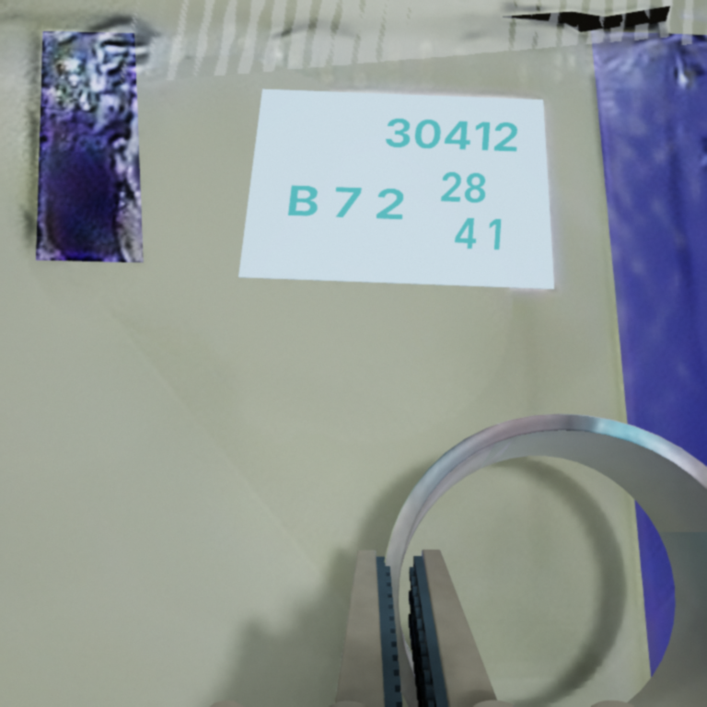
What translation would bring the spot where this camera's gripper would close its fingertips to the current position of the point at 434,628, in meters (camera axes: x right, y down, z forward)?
(0.005, -0.003, -0.028)

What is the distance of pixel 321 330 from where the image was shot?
10.83 inches

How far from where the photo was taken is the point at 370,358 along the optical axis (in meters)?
0.274

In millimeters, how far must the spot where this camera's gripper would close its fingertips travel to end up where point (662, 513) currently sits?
83

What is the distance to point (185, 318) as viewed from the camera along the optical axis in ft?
0.902

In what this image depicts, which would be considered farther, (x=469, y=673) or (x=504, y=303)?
(x=504, y=303)

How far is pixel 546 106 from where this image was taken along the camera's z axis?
0.960 ft

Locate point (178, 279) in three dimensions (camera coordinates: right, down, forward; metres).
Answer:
(-0.063, -0.027, 0.278)

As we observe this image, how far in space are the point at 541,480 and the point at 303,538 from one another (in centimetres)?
8.4

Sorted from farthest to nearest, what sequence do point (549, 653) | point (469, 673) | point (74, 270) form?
1. point (74, 270)
2. point (549, 653)
3. point (469, 673)

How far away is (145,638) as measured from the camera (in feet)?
0.837

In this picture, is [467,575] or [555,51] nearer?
[467,575]

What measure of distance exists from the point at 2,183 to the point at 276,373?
0.123 meters

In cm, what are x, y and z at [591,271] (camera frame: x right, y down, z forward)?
(8.7, -3.0, 28.1)

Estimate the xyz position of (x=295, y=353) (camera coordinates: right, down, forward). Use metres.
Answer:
(-0.020, 0.000, 0.273)

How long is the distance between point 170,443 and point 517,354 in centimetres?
12.6

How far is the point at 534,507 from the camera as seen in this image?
26.5 centimetres

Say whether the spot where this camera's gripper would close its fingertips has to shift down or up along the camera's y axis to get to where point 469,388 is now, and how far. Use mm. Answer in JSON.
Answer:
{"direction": "up", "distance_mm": 44}

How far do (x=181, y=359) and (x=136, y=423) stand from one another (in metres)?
0.027

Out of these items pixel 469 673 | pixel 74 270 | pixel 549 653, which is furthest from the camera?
pixel 74 270

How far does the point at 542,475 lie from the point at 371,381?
0.068 m

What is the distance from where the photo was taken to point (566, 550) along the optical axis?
26.3 centimetres

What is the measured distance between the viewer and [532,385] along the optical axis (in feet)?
0.896

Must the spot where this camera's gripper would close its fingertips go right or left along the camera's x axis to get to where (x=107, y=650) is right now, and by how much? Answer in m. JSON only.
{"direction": "left", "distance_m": 0.092}

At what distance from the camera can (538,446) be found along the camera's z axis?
207 mm

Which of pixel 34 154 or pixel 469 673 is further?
pixel 34 154

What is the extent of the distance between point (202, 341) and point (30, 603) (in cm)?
10.4
